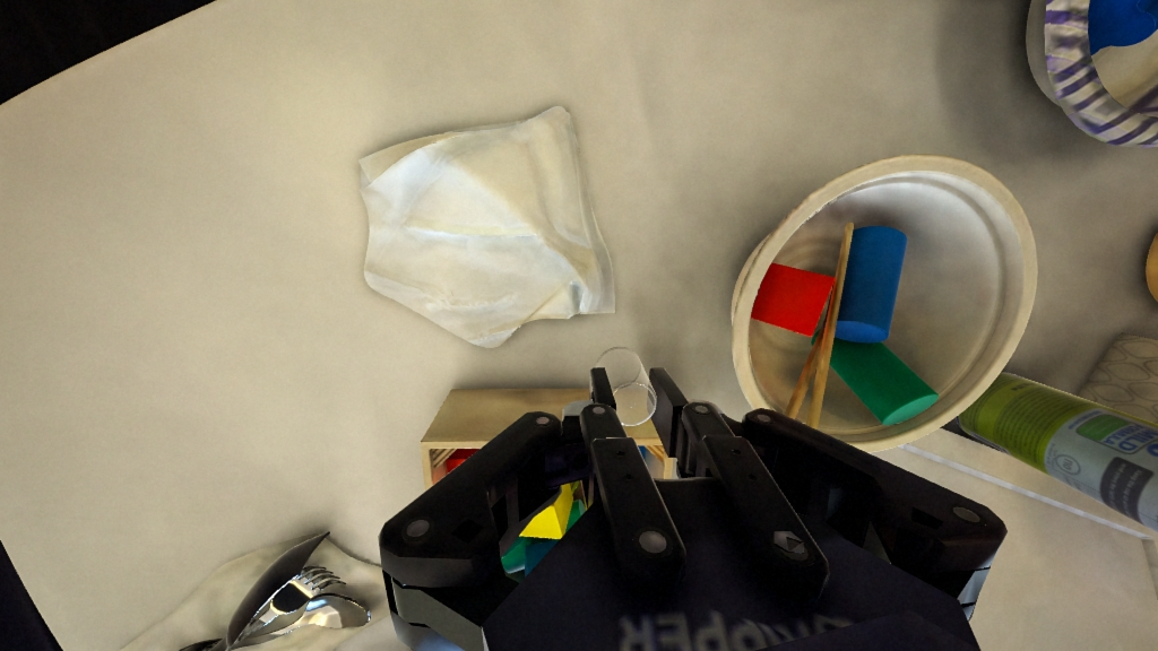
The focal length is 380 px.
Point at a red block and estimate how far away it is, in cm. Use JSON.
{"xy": [779, 294], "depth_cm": 18.4}
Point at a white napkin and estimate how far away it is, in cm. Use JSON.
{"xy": [480, 253], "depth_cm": 21.9}
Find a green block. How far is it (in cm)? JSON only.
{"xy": [875, 363], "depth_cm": 20.8}
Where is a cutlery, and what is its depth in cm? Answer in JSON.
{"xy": [293, 598], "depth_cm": 27.8}
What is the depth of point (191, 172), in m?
0.205
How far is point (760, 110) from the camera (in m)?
0.213
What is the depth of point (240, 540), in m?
0.270
